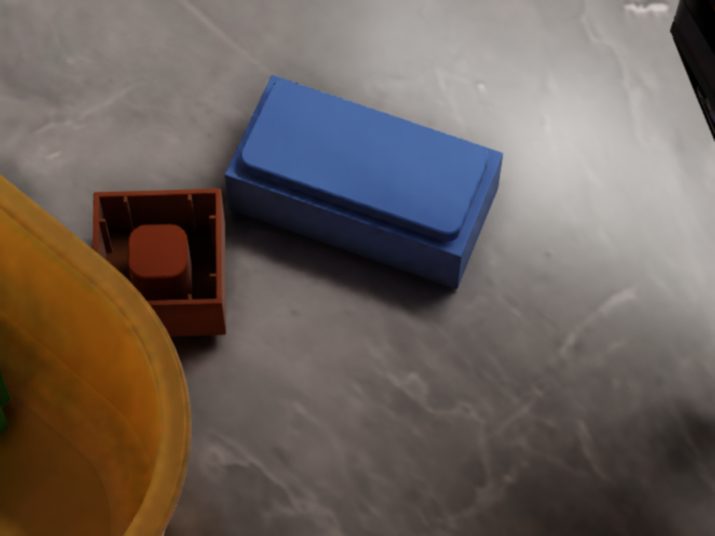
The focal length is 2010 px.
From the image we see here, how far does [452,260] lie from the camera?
1.648 feet

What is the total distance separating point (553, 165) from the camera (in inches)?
21.01

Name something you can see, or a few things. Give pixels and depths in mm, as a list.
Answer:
- blue toy brick [303, 155]: 506 mm

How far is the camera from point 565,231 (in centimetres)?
52.5

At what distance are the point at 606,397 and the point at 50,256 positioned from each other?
146 mm

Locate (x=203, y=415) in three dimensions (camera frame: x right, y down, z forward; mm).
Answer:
(-38, 37, 502)

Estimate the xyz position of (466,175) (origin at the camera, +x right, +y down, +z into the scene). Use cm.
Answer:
(2.7, -2.3, 50.4)

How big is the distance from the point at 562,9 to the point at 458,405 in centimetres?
12.1

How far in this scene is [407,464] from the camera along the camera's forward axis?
497 millimetres

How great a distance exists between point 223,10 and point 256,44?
14 millimetres

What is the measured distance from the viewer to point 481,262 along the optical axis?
1.709 ft

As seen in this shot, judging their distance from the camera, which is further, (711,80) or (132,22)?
(132,22)

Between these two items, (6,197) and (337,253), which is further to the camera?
(337,253)

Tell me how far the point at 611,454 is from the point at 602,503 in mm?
13

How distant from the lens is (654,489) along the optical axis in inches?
19.46

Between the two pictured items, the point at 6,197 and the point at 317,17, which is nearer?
the point at 6,197

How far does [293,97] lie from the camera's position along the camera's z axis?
51.4 centimetres

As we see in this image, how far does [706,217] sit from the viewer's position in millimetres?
527
